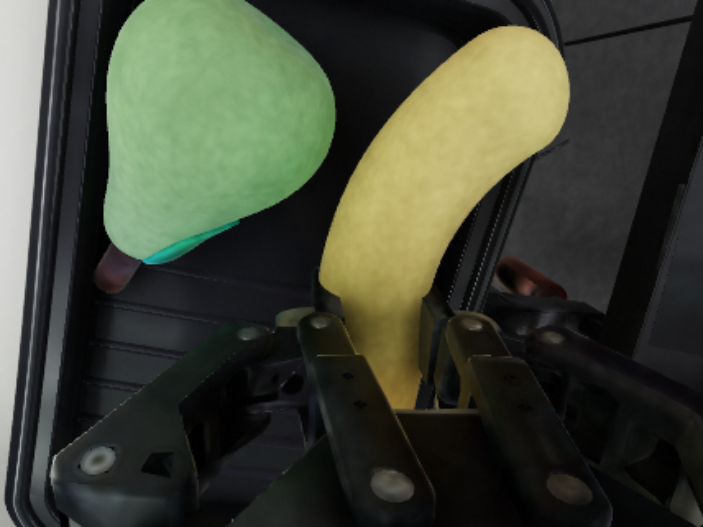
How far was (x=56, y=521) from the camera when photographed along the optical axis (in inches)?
6.93

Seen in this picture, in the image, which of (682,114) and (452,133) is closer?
(452,133)

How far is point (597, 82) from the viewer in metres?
1.066

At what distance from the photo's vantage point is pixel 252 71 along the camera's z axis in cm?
10.9

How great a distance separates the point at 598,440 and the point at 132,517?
0.107 meters

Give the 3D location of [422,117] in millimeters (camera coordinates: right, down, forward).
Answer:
(17, -37, 129)

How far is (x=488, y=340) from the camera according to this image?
0.411ft

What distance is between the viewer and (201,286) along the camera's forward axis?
185 mm

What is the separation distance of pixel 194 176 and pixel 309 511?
78mm

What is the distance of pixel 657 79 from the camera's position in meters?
1.098

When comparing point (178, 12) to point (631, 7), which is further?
point (631, 7)

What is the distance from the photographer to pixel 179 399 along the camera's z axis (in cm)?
9.4

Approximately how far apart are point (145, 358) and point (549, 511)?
0.157 m

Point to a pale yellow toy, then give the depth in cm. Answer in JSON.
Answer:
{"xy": [496, 112], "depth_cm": 12.1}

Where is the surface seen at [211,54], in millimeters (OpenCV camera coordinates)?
(-31, -46, 106)

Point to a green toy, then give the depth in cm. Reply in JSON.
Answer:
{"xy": [224, 110], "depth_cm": 10.8}

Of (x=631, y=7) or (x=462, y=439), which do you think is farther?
(x=631, y=7)

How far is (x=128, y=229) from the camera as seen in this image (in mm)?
138
